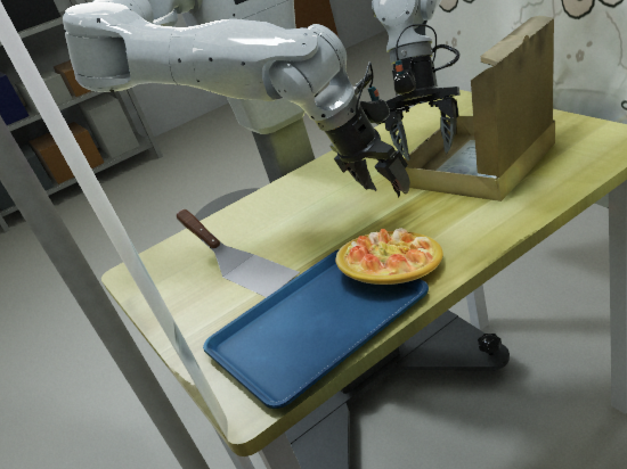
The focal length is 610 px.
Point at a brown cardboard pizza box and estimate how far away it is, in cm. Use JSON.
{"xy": [509, 85], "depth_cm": 98.1}
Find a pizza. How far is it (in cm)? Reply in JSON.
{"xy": [358, 257], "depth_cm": 94.8}
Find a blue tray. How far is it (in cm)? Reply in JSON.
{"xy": [317, 310], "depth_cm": 93.7}
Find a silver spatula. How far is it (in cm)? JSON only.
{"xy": [246, 264], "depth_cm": 110.6}
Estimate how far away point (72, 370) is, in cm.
225.0
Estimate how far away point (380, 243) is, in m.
0.99
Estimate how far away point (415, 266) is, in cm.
91.5
